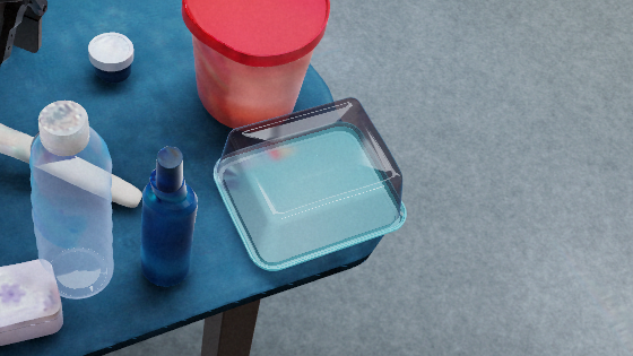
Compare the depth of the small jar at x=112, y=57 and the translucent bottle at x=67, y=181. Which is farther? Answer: Farther: the small jar
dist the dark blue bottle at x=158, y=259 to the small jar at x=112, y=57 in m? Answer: Best guess: 0.21 metres.
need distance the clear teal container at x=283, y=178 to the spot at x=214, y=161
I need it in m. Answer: I get 0.10 metres.
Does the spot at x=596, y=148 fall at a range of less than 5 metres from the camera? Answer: yes
